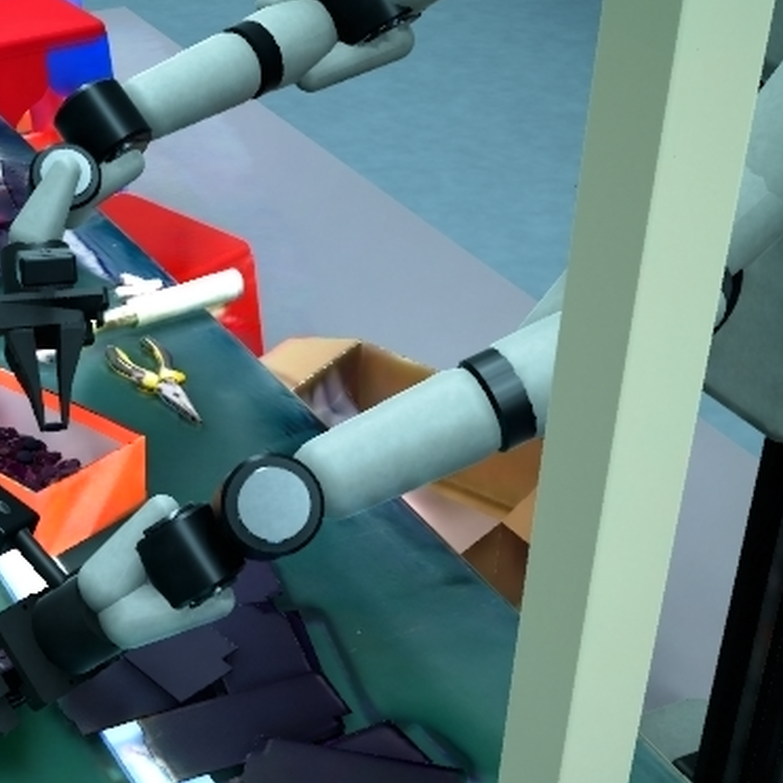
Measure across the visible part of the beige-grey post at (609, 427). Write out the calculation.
True size: about 4.8 cm
Edges: (547, 417), (692, 441)
Apparent size = sqrt((692 - 547)^2 + (441 - 417)^2) = 147 px
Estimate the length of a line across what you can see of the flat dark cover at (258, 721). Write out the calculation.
True size: about 14.1 cm
Edges: (151, 753), (342, 698)
Apparent size = sqrt((342 - 151)^2 + (753 - 698)^2) = 199 px
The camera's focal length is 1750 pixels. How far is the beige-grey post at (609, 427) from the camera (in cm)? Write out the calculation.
Distance from the camera = focal length * true size / apparent size = 1750 * 4.8 / 147 = 57.1 cm
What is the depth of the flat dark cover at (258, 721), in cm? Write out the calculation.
Distance from the camera = focal length * true size / apparent size = 1750 * 14.1 / 199 = 124.0 cm
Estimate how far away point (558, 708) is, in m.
0.640
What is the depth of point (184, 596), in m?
1.082
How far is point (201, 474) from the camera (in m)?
1.458
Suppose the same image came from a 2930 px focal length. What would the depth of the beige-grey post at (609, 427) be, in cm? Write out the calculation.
Distance from the camera = focal length * true size / apparent size = 2930 * 4.8 / 147 = 95.7 cm
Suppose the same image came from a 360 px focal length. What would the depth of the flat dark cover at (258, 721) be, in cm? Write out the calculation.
Distance from the camera = focal length * true size / apparent size = 360 * 14.1 / 199 = 25.5 cm
